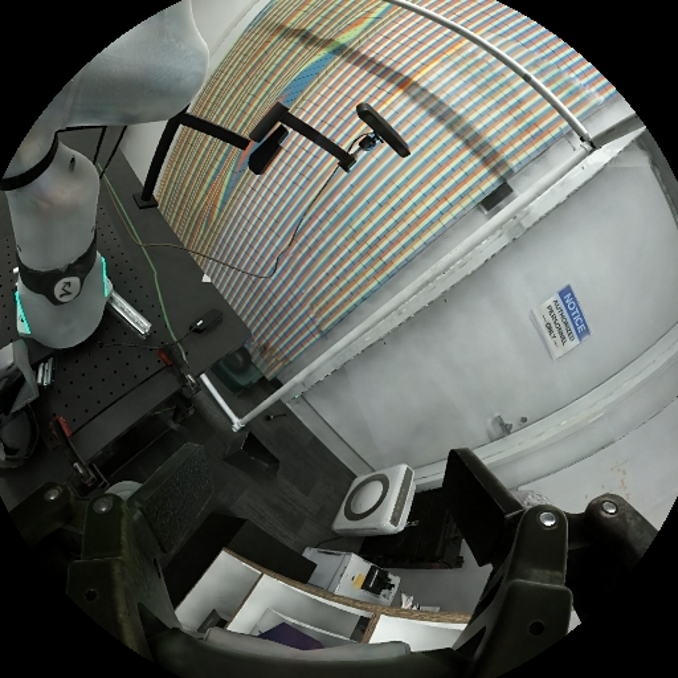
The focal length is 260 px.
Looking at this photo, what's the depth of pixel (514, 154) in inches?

21.2

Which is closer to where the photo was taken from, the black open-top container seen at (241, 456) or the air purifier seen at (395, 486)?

black open-top container

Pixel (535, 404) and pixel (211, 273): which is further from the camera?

pixel (211, 273)

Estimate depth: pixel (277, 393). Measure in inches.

39.7

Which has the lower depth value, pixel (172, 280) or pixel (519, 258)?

pixel (172, 280)

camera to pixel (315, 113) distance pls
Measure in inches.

28.7

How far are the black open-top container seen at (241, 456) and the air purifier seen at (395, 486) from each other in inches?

30.3

